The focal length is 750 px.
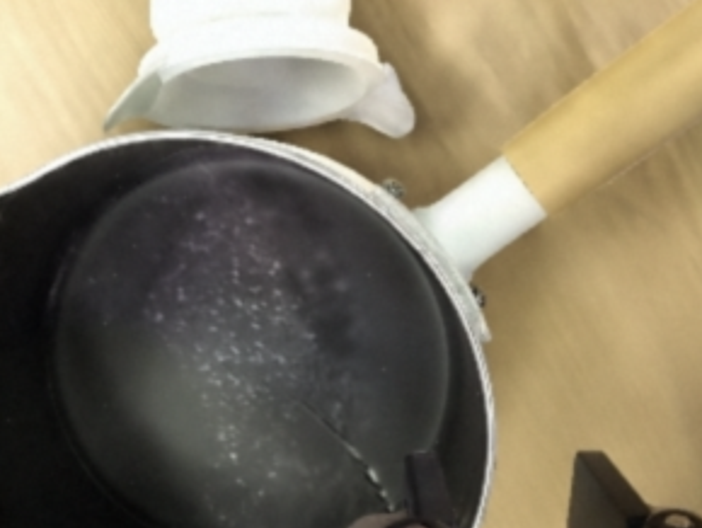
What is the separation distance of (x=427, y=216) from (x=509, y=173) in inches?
0.91

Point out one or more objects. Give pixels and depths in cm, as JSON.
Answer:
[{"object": "saucepan", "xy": [100, 374], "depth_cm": 26.6}, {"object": "white wavy container", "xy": [286, 3], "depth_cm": 19.0}]

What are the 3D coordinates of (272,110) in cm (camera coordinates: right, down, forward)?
(-2.6, -5.1, 24.5)

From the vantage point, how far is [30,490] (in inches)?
9.28

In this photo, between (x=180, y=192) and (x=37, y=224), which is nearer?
(x=37, y=224)

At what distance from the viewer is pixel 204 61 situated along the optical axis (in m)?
0.19

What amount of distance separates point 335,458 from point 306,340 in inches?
1.78

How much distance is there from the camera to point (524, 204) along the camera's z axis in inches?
6.97

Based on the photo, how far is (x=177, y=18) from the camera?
19.5 centimetres

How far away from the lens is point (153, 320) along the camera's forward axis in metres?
0.26

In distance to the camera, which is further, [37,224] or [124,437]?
[124,437]

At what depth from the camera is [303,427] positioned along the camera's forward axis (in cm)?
26.4

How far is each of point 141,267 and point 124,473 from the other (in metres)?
0.08

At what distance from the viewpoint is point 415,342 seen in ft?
0.84

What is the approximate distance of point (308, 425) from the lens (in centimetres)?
26.4

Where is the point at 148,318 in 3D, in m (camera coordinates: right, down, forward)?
(-0.072, 0.019, 0.262)

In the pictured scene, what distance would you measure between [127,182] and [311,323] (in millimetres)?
81
